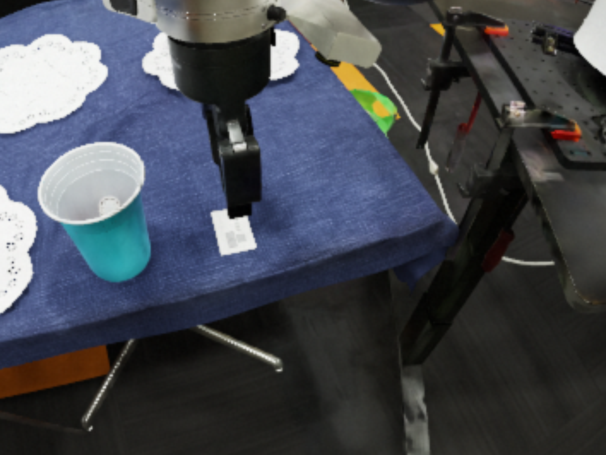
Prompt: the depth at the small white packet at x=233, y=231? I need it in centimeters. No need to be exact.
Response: 49

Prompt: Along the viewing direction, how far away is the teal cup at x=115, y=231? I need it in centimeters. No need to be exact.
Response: 38

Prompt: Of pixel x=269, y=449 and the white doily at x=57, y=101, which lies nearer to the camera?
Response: white doily at x=57, y=101

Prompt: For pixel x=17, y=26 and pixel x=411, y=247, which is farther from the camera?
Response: pixel x=17, y=26

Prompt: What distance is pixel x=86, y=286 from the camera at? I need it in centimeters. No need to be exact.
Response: 44

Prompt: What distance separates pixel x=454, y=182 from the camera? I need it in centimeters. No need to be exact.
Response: 160

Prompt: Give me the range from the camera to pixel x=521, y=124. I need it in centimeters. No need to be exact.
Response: 44

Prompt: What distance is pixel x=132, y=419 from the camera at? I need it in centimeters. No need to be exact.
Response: 104

